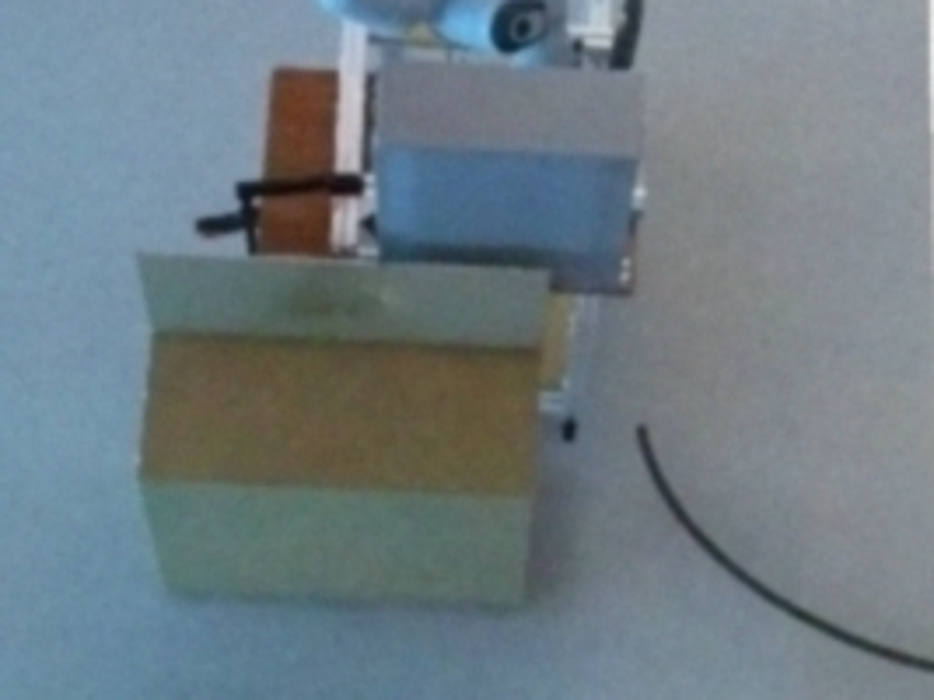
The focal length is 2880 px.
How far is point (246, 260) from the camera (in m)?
4.387
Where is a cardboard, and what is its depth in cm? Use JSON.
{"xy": [379, 435], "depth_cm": 459.5}
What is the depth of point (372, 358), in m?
4.651
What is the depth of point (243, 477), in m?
4.545
